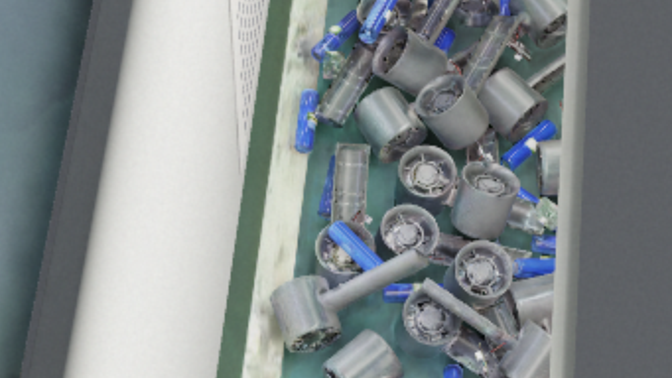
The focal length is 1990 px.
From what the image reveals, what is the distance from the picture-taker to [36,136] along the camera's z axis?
6.236ft

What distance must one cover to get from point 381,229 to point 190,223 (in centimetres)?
70.7

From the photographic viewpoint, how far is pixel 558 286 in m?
0.703

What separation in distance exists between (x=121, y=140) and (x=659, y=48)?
22.4 cm

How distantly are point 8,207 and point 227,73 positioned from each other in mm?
692

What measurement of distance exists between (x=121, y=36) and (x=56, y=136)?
113.7 centimetres

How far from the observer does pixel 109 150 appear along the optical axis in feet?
2.551

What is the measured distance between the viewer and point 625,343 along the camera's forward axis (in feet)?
2.170

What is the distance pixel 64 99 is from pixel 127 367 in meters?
1.056

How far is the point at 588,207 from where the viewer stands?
0.686m

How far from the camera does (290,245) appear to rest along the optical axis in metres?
1.846

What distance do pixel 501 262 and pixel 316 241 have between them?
16.7 cm

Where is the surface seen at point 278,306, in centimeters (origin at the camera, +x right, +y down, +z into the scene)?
(-5.0, 10.4, 177.3)

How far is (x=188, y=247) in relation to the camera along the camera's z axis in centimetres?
109.3

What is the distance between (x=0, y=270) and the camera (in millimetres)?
1833

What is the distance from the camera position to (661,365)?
2.158 ft

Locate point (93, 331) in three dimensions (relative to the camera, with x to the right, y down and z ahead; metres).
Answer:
(-0.094, 0.055, 0.783)

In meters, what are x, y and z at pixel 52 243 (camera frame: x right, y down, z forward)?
(-0.095, 0.018, 0.677)
